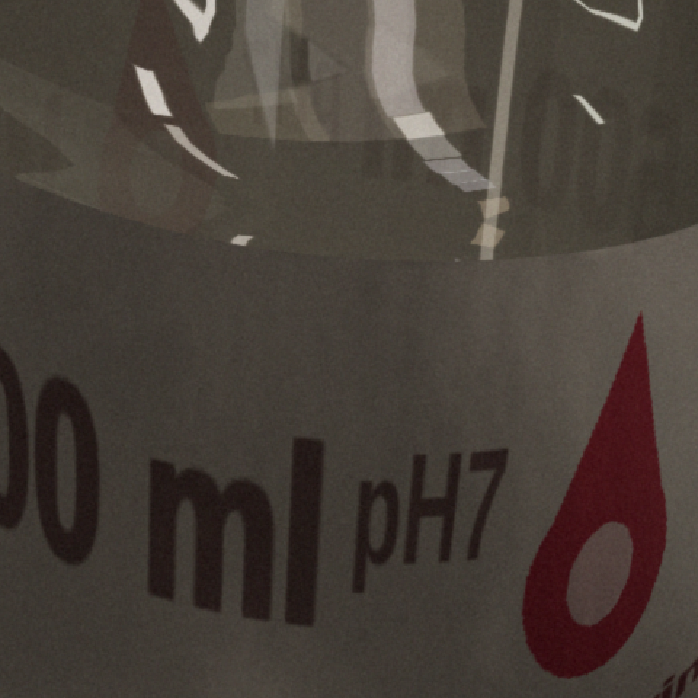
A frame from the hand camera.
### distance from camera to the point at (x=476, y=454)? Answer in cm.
9.0

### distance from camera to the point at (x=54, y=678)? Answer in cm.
10.6

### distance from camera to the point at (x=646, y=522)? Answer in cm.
10.0

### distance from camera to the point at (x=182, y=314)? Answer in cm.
8.8

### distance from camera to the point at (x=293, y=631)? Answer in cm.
9.7

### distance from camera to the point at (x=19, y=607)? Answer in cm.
10.5

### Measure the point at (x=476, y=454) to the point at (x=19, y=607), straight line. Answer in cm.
3.1

